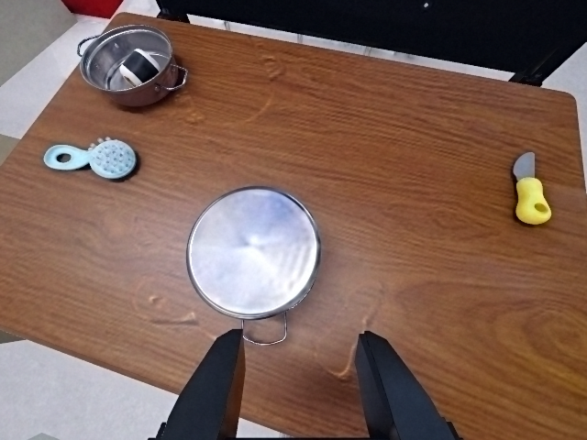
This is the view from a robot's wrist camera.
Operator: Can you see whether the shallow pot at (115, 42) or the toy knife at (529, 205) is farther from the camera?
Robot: the shallow pot
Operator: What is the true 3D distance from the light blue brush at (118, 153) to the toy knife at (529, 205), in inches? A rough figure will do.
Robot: ~16 inches
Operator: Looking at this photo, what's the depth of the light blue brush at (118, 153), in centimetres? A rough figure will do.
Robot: ~24 centimetres
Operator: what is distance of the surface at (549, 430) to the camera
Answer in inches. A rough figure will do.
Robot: ~7 inches
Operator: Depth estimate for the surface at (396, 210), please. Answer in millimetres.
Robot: ~231 millimetres
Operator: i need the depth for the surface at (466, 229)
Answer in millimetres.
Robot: ~224 millimetres
